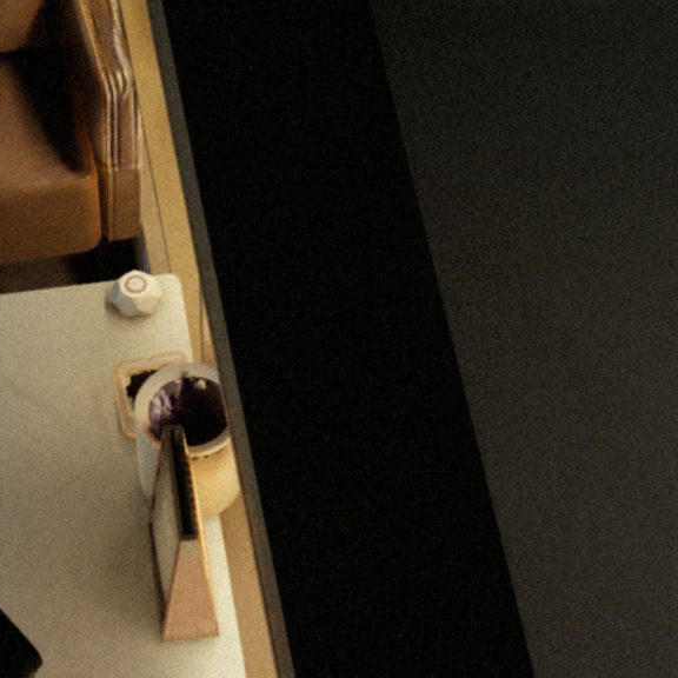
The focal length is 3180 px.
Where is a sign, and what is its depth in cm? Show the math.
Location: (185, 572)
Edges: (162, 436), (190, 638)
Size in pixels = √((190 - 162)² + (638 - 436)²) = 204 px
True size ≈ 25.5 cm
Distance = focal length · true size / size in pixels = 3180 · 25.5 / 204 = 397.5 cm
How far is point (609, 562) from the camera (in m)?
4.696
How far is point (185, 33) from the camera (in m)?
3.792
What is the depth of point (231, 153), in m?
3.687
